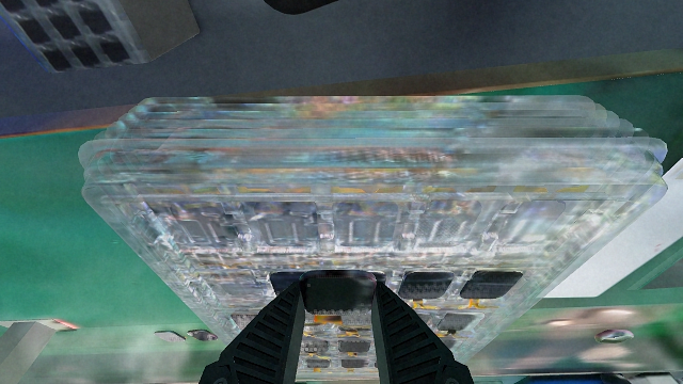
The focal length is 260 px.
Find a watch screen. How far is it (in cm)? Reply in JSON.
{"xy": [355, 292], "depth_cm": 12.6}
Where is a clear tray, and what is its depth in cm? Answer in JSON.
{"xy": [147, 192], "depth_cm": 11.9}
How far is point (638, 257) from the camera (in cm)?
27.4
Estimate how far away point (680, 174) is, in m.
0.192
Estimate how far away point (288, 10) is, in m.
0.459
